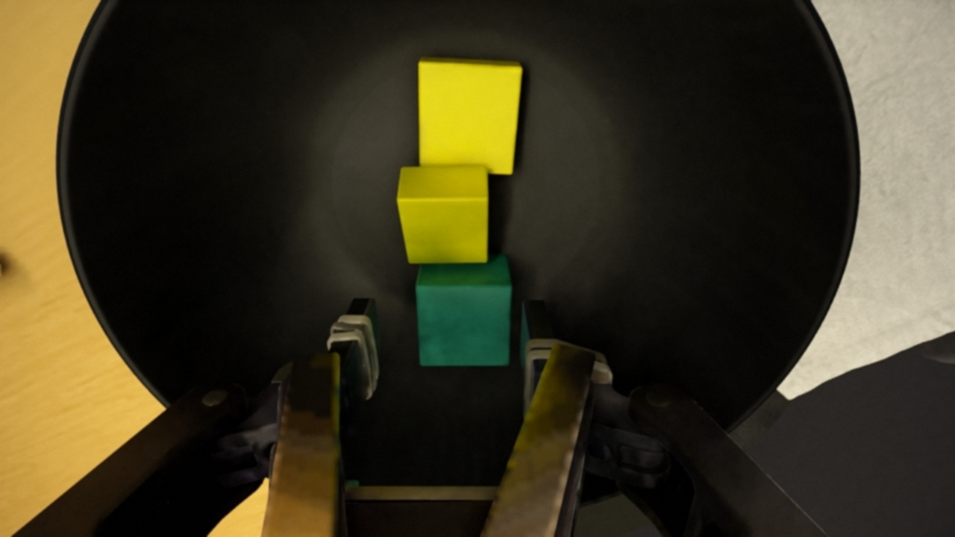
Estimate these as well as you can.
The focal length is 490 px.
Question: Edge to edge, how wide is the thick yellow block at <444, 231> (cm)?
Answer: 2.6 cm

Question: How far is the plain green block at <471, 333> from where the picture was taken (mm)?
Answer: 162 mm

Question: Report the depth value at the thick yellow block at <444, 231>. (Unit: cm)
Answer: 15.1 cm

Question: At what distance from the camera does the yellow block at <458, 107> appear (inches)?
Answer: 5.6 in

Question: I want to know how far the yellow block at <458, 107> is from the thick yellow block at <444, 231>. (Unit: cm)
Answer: 3.7 cm

